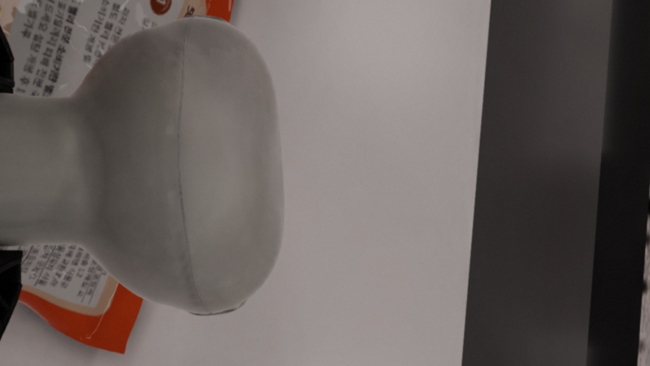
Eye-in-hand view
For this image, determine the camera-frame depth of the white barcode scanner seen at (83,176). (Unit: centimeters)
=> Maybe 17.1 centimetres.
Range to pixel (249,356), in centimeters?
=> Depth: 38.7 centimetres.
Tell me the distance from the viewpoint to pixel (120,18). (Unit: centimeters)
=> Estimated at 31.0 centimetres.
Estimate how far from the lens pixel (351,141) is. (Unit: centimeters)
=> It's about 41.3 centimetres away.
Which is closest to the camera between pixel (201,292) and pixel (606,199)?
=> Pretty sure it's pixel (201,292).
